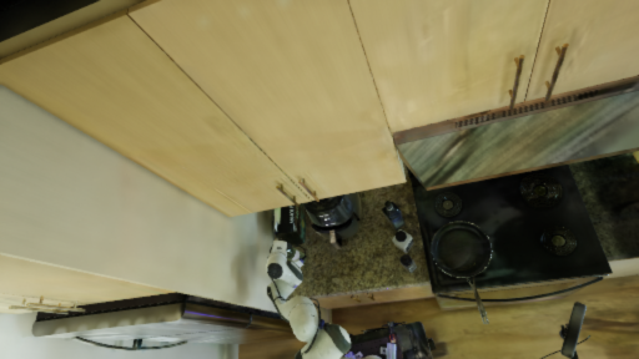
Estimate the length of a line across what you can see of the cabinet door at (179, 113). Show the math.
Actual size ≈ 80.1 cm
Edges: (50, 38), (290, 178)
Apparent size = √((290 − 50)² + (178 − 38)²) = 278 px
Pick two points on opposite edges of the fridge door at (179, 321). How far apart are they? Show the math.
Actual size ≈ 79.5 cm
Edges: (61, 337), (248, 313)
Apparent size = √((248 − 61)² + (337 − 313)²) = 189 px
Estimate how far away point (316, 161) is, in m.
1.300
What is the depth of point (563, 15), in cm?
79.2
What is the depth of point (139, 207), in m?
1.203
